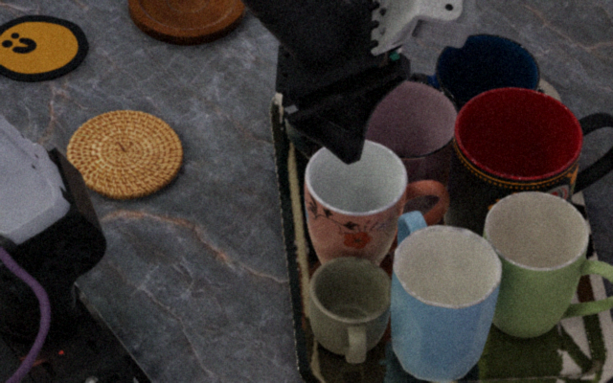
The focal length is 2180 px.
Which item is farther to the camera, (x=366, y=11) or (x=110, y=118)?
(x=110, y=118)

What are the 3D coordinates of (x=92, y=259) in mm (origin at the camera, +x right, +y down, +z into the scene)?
(-162, 51, 1646)

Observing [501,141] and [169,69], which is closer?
[501,141]

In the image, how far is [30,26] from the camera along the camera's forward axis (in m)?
1.975

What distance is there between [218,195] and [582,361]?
0.341 meters

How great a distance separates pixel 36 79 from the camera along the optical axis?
1931mm

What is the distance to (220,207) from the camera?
184.5 centimetres

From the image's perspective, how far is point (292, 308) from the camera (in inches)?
69.21

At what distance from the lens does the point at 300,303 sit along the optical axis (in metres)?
1.762

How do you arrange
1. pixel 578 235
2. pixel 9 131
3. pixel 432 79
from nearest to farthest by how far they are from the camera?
1. pixel 9 131
2. pixel 578 235
3. pixel 432 79

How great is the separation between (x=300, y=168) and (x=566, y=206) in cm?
26.2

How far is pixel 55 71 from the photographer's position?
6.361 feet

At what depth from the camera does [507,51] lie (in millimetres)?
1872

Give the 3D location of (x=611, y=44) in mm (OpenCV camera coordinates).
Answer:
(279, -134, 1993)

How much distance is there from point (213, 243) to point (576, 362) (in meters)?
0.317

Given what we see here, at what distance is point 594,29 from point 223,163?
0.381 meters

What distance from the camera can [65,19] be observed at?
1988mm
